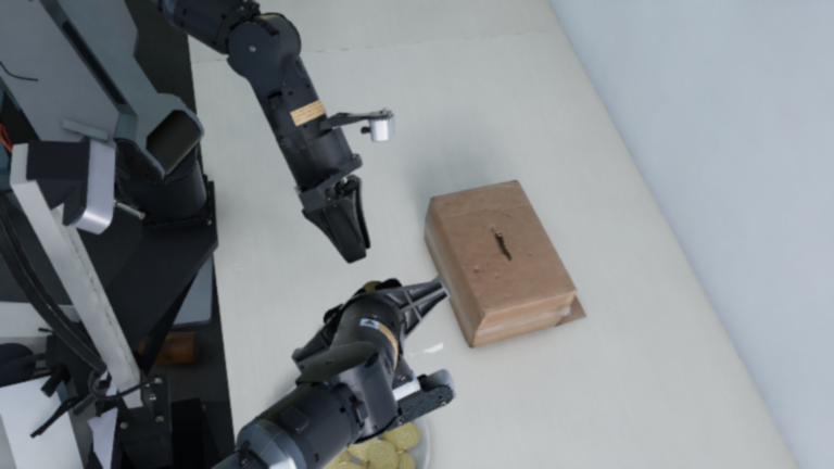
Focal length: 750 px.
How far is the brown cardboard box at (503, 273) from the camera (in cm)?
103.4
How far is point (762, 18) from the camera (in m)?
0.912
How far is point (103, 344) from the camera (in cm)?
73.1
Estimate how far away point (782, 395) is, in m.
0.980
